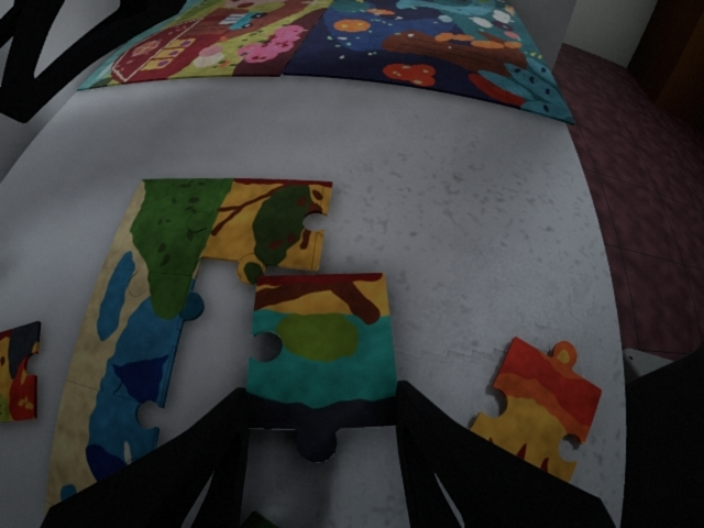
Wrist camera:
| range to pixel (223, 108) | 222 mm |
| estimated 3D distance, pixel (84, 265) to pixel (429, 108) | 235 mm |
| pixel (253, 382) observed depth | 114 mm |
